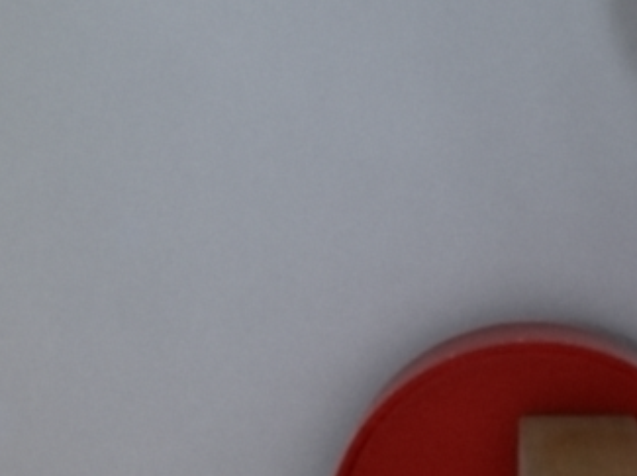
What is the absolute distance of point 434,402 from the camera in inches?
8.67

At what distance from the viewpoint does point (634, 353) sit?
0.225m

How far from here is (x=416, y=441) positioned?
0.222 meters

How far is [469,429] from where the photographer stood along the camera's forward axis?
22.1 cm

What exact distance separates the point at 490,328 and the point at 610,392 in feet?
0.068

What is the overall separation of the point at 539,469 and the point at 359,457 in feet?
0.112

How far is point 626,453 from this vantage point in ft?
0.665

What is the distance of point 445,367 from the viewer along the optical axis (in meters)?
0.216

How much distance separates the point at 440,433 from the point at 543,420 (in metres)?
0.016

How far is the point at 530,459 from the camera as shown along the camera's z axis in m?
0.202

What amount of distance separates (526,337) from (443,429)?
0.060ft

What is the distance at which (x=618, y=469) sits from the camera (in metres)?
0.198

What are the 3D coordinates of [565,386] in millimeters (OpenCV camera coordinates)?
(36, 22, 218)

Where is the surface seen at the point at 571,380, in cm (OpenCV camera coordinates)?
(3.7, 2.1, 21.8)

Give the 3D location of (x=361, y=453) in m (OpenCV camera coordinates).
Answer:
(0.006, 0.032, 0.224)

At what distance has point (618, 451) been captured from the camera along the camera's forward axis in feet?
0.668
